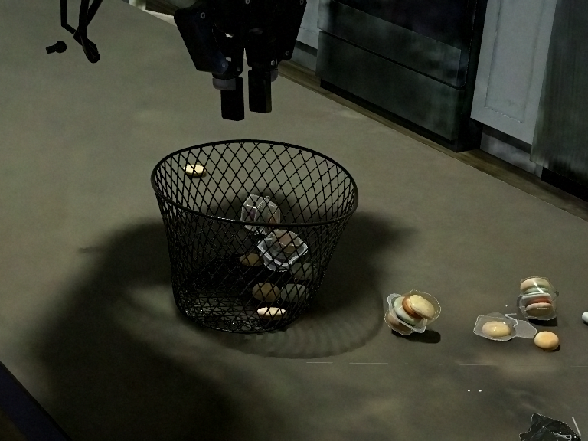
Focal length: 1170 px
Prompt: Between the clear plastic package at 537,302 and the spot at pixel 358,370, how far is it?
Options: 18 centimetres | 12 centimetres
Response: 18 centimetres

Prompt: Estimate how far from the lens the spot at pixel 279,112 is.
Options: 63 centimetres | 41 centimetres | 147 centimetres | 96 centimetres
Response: 147 centimetres

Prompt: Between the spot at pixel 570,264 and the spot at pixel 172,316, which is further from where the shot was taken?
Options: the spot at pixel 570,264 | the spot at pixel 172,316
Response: the spot at pixel 570,264

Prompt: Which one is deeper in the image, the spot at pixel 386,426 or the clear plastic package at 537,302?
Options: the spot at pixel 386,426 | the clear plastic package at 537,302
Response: the clear plastic package at 537,302

